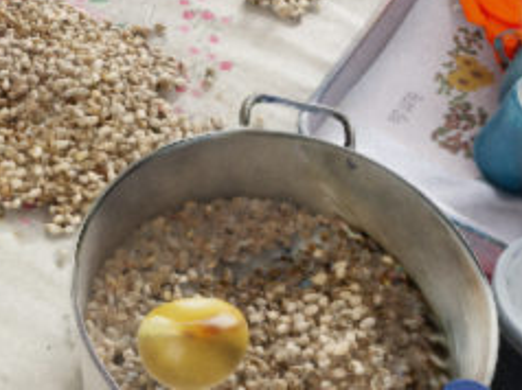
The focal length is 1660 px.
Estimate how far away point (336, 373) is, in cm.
111.4
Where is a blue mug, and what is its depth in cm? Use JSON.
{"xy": [516, 141], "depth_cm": 130.3}
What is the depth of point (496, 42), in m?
1.41
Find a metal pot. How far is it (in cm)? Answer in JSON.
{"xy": [240, 158], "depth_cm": 122.0}
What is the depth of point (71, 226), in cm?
127.2
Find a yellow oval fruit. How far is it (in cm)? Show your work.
Location: (200, 342)
Edges: (135, 343), (247, 343)
Size in the image = 247 − 135 = 112 px
Physical size ≈ 7.3 cm
Distance from the camera = focal length × physical size ÷ size in the image = 1660 × 7.3 ÷ 112 = 108.2 cm
